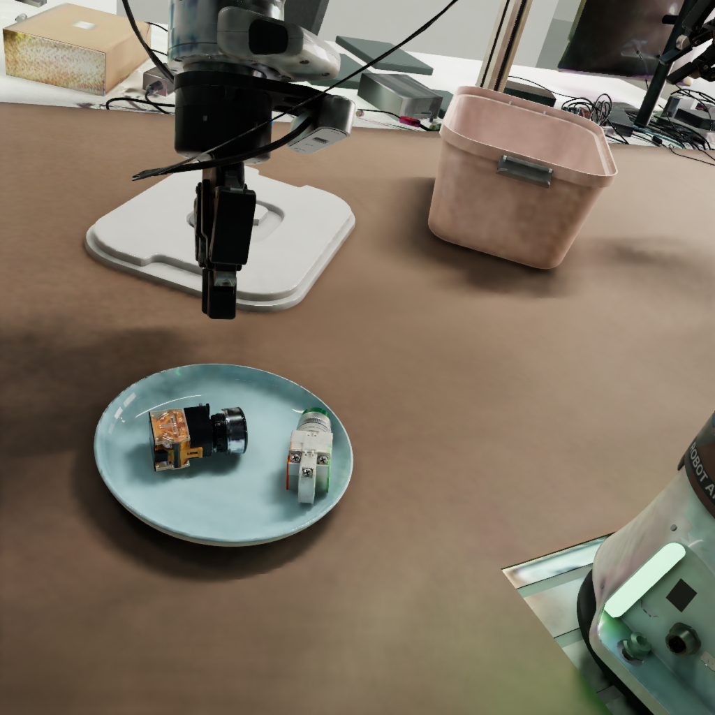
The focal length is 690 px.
Calculate the distance from the carton at x=33, y=49 to the white switch at x=316, y=433.
About 94.1 cm
Depth reading at the carton at x=33, y=49?
About 109.9 cm
From where the camera sits, does the white switch at x=316, y=433 lie nearer than the container at x=499, y=169?
Yes
What distance separates point x=360, y=476 from the camera?
About 53.2 cm
How far is the orange black switch at x=181, y=441 from where the picture was taken?
About 47.6 cm
